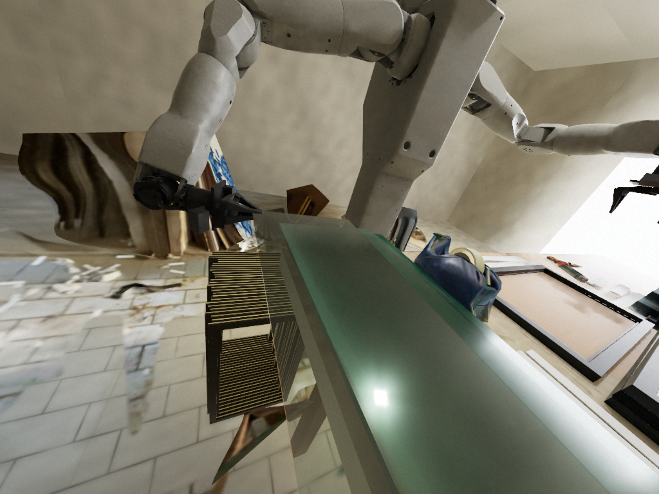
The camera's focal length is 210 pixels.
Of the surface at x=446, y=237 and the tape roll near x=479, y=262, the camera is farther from the surface at x=446, y=237.
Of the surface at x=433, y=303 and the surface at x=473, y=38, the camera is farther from the surface at x=473, y=38.
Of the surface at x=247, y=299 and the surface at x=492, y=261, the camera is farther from the surface at x=492, y=261.
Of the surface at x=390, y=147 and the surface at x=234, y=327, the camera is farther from the surface at x=390, y=147.
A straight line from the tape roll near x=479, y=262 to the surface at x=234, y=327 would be 26 inches long.
